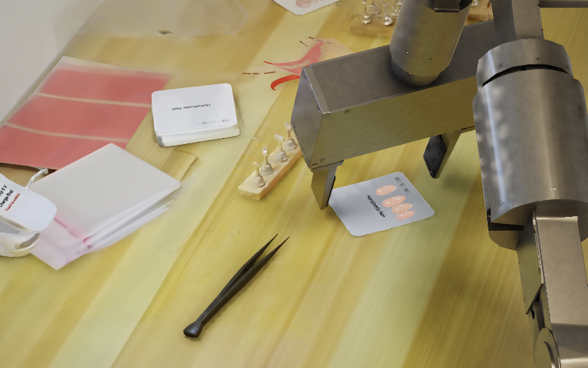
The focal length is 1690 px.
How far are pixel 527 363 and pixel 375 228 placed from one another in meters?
0.208

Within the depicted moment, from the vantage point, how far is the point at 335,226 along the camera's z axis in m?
1.394

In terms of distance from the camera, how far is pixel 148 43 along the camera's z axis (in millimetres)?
1684

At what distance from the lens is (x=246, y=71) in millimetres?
1623

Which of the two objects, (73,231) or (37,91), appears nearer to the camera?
(73,231)

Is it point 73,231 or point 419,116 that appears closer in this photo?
point 419,116

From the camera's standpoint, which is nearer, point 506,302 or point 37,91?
point 506,302

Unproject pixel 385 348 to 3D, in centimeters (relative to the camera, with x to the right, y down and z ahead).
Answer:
(6.8, 12.2, 125.6)

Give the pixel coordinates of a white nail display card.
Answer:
(377,212)

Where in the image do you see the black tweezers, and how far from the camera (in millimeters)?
(194, 332), 1276 millimeters

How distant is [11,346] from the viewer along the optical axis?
4.227ft

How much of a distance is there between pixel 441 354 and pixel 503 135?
10.25 inches

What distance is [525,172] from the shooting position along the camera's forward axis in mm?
1019

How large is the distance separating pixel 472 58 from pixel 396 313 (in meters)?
0.202

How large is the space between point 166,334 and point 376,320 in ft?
0.526

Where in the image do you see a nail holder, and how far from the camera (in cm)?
[284, 157], 146.5 cm

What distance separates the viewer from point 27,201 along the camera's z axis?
139.2cm

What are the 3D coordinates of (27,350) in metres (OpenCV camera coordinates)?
(-0.202, 0.126, 1.282)

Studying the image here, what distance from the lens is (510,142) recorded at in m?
1.033

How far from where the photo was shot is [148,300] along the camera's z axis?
1325 mm
